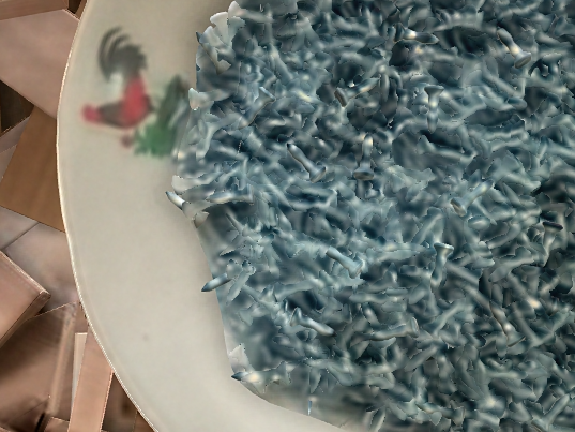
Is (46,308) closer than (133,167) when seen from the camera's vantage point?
No

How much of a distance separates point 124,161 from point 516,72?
0.349 ft

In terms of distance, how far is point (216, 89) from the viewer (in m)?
0.328

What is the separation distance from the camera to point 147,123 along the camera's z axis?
321 millimetres

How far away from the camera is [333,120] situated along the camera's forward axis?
0.323 meters

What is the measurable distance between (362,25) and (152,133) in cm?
6.4

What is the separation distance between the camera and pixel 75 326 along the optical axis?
55.7 cm

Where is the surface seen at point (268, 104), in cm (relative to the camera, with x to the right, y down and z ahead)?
(-0.5, -3.0, 32.4)

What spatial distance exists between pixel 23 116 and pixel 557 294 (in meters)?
0.376

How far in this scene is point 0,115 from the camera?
617 mm

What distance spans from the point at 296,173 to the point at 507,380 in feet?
0.251

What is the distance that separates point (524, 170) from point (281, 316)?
0.074 m

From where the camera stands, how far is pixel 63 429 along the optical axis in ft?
1.756

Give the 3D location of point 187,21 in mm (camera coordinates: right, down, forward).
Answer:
(-27, -52, 326)

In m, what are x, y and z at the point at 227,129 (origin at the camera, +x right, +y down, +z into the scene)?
(-0.016, -0.023, 0.322)

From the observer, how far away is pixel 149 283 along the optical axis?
0.315 metres

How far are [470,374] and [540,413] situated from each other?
20mm

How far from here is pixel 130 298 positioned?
12.28 inches

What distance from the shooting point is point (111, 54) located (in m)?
0.316

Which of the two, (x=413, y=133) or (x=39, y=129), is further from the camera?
(x=39, y=129)

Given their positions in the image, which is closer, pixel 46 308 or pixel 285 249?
pixel 285 249
